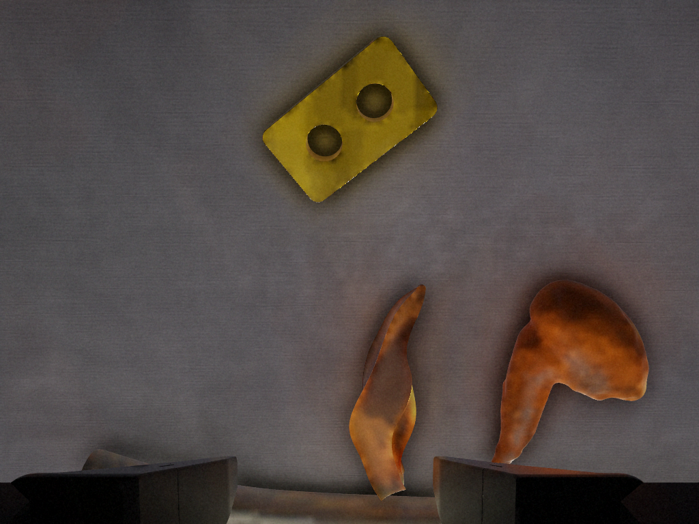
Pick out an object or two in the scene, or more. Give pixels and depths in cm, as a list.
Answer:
- orange chicken (579, 331): 20.6 cm
- orange-brown twisted food (394, 403): 21.7 cm

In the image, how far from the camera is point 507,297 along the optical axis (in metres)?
0.225

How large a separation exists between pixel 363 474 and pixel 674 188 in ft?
0.516

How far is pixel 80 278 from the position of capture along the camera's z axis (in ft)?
0.730

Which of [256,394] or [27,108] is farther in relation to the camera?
[256,394]

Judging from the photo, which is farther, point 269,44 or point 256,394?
point 256,394

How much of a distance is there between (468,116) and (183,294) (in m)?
0.116

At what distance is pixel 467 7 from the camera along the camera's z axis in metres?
0.191

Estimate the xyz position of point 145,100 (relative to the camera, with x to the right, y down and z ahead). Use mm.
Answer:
(-65, -52, 200)

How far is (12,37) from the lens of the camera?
19.4cm

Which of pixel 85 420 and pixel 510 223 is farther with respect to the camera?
pixel 85 420

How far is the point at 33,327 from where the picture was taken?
0.753 ft

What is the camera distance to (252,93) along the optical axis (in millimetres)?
200

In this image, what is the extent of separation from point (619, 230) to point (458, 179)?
0.059 metres

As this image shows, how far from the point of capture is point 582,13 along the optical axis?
0.627 ft

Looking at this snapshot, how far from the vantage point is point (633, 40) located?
7.63 inches

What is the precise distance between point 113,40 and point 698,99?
0.608 ft

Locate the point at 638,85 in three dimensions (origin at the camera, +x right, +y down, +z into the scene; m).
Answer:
(0.092, -0.056, 0.199)
